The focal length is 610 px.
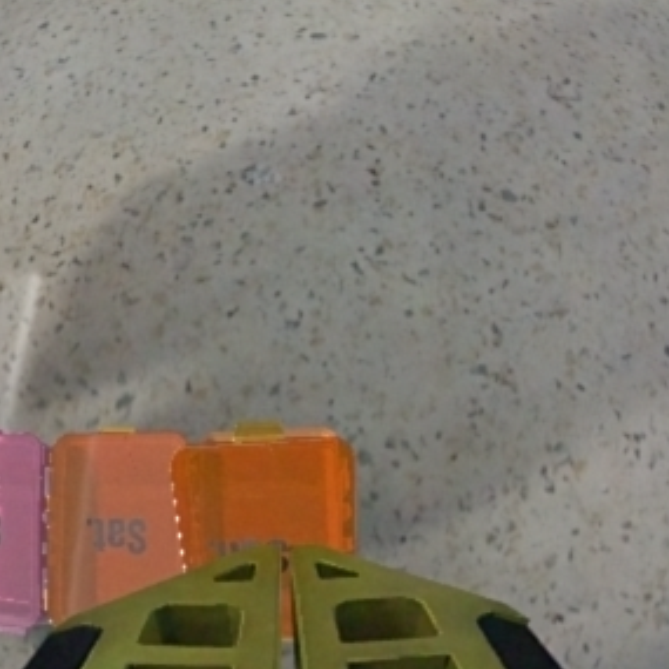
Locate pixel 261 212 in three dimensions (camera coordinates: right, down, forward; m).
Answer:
(-0.019, -0.033, 0.161)

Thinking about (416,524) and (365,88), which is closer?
(416,524)

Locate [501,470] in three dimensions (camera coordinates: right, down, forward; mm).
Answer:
(39, 32, 137)

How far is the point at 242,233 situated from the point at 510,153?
3.30 inches

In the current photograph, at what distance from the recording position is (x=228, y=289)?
151mm

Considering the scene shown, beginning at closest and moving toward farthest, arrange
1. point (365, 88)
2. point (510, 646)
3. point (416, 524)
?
point (510, 646) → point (416, 524) → point (365, 88)

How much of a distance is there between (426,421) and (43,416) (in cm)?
9.2

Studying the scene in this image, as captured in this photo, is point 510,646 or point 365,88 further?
point 365,88

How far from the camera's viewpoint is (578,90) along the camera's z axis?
0.188 m

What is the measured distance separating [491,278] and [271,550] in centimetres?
10.0

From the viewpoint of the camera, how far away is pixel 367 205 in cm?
16.3

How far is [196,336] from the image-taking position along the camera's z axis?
14.6 cm

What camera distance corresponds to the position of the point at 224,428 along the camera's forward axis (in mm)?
138

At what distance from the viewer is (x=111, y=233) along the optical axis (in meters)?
0.157

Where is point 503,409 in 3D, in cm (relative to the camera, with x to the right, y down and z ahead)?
(4.1, 1.8, 14.3)

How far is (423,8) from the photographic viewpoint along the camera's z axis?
0.655ft

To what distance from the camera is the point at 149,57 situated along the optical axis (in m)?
0.184

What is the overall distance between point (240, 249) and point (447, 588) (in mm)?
108

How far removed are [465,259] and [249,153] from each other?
68 mm

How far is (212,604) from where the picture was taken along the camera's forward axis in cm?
6.7

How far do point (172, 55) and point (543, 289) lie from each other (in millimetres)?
139

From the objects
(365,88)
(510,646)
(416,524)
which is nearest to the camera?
(510,646)
